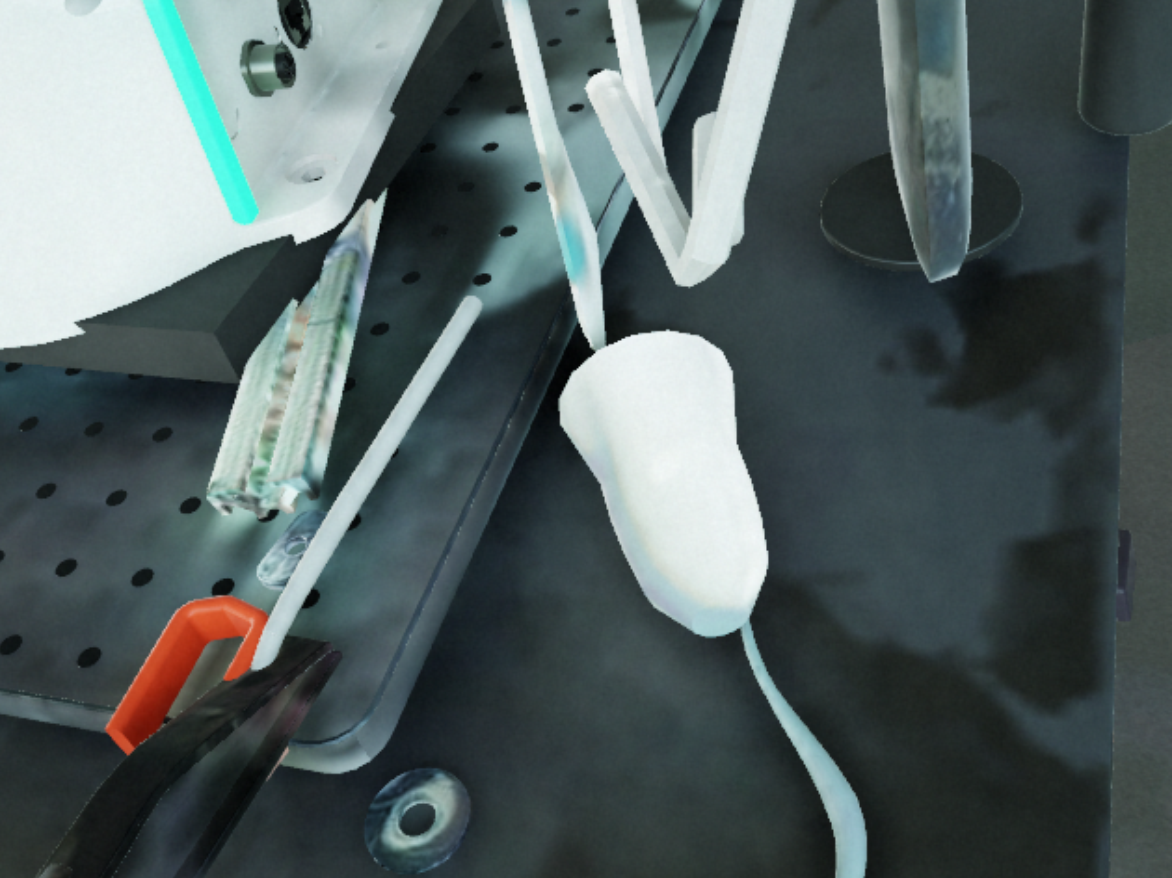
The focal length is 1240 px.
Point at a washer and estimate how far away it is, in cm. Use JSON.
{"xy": [434, 787], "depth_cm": 28.5}
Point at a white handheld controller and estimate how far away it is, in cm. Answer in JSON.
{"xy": [704, 540], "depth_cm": 27.9}
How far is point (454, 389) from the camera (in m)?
0.350
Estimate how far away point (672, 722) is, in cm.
28.7
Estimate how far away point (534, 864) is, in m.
0.269
